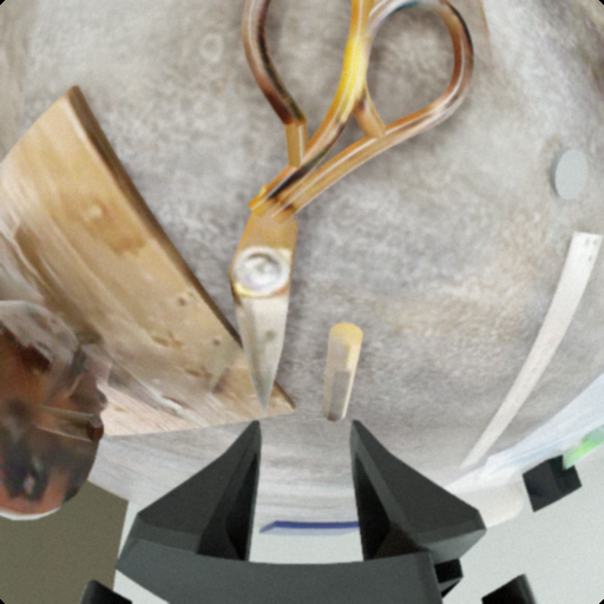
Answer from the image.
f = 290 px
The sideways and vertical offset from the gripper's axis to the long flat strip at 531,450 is 30 centimeters right and 17 centimeters down.
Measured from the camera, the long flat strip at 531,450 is 26 centimeters away.
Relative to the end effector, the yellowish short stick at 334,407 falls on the right.
